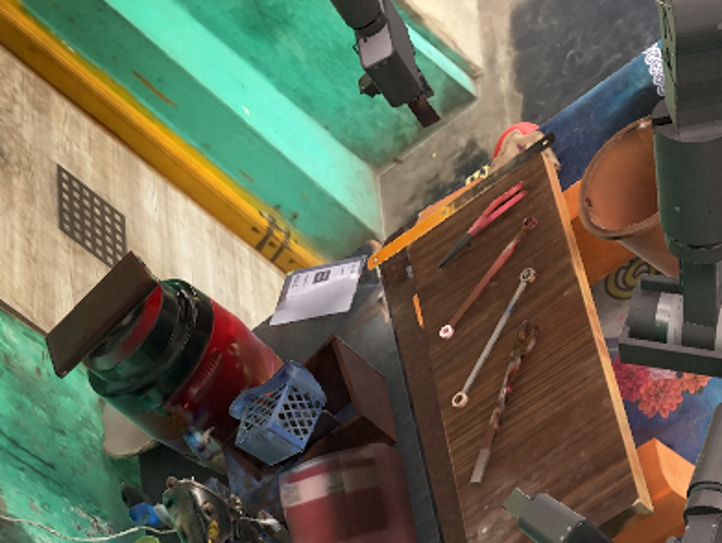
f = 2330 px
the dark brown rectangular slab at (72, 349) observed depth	3.06 m.
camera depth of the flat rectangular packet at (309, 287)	3.28 m.
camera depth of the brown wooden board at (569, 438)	2.56 m.
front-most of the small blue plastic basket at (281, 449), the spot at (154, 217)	The small blue plastic basket at (281, 449).
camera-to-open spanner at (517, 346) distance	2.69 m.
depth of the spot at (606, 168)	2.78 m.
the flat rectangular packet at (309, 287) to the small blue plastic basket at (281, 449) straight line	0.44 m.
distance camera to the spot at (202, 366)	3.04 m.
